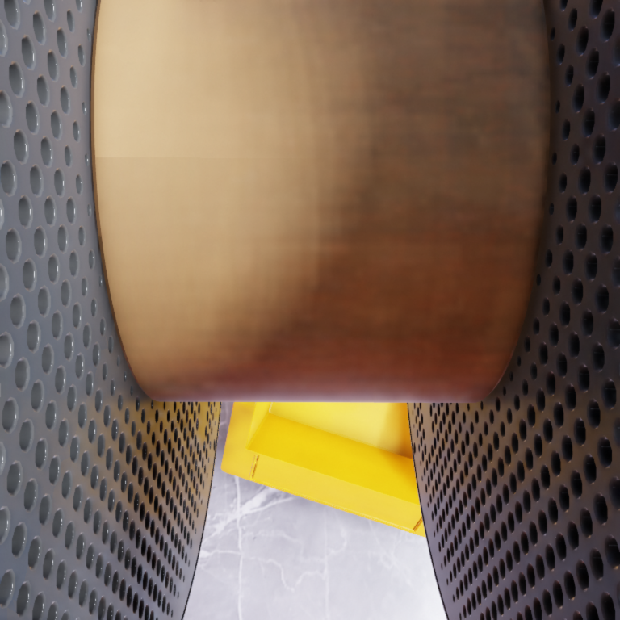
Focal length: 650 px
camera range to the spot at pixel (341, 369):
10 cm
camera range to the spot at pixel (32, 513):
7 cm
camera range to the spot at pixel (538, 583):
9 cm
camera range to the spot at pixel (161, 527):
13 cm
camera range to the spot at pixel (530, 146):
9 cm
